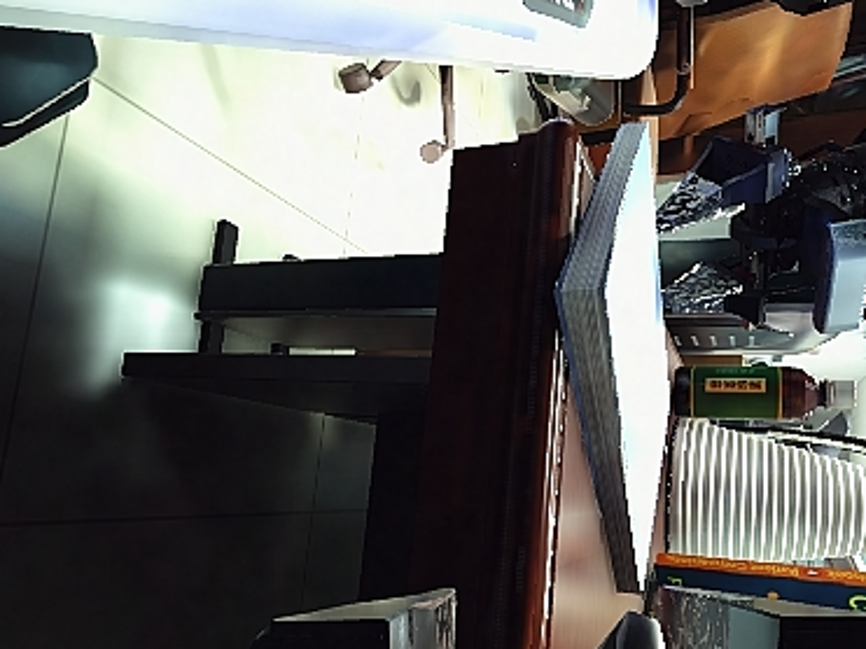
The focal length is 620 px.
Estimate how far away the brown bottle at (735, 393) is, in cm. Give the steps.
Real size ≈ 14.6 cm
Edges: (672, 393), (825, 393)
Size in pixels = 825 - 672 = 153 px
Distance from the camera = focal length × real size / size in pixels = 620 × 14.6 / 153 = 59.2 cm
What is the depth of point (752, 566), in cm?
49.1
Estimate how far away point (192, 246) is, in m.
0.997
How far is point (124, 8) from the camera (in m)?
0.112
